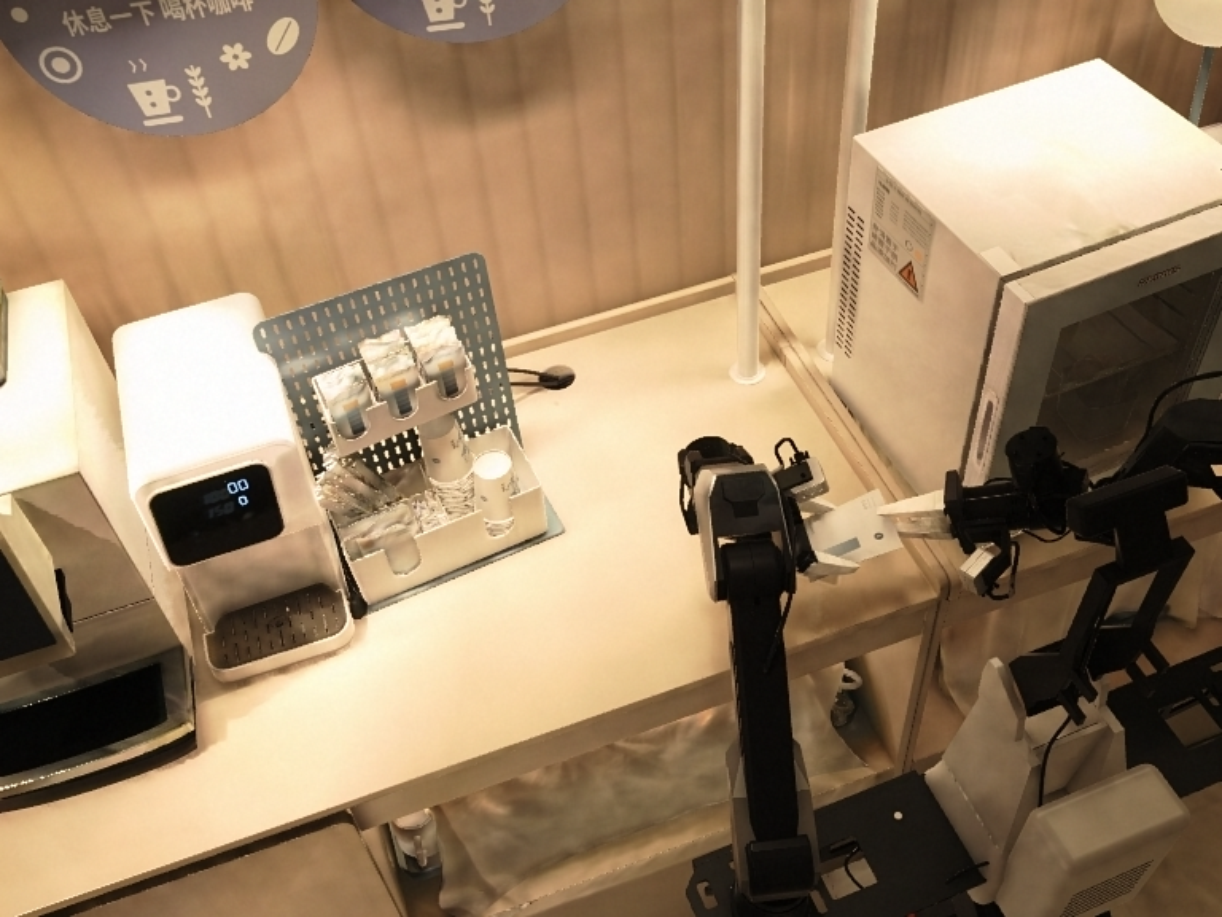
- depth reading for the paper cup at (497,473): 5 feet
